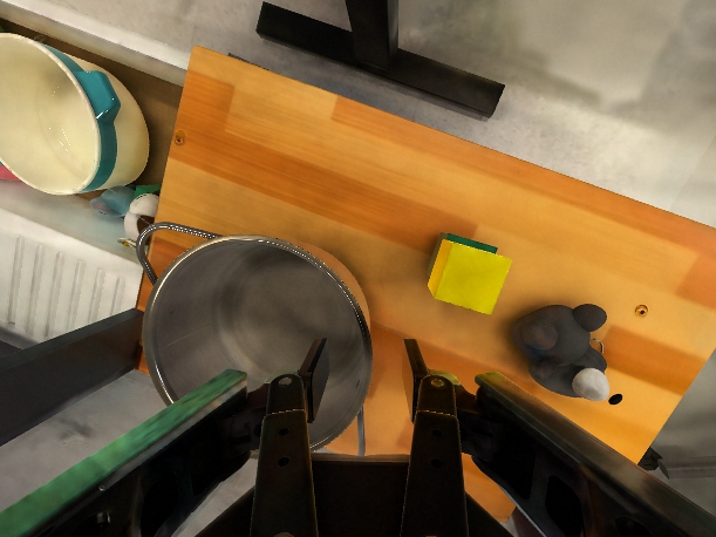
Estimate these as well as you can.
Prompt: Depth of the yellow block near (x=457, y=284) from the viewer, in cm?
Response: 13.5 cm

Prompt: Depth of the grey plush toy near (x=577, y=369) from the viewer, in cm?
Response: 16.3 cm

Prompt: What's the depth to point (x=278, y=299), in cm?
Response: 21.0 cm

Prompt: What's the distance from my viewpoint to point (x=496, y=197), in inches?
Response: 7.1 in

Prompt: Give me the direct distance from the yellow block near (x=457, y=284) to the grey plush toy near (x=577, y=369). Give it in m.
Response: 0.102 m

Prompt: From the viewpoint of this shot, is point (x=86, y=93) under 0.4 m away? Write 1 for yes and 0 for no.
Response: 1

